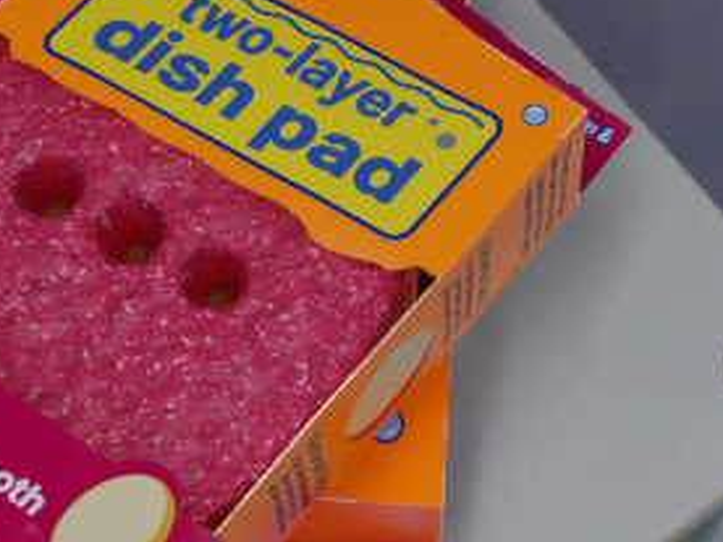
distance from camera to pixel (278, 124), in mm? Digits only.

397

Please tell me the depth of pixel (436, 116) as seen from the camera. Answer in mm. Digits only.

397

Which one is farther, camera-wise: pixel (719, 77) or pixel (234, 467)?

pixel (719, 77)

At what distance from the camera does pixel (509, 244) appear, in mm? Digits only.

407

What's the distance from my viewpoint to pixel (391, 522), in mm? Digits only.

427

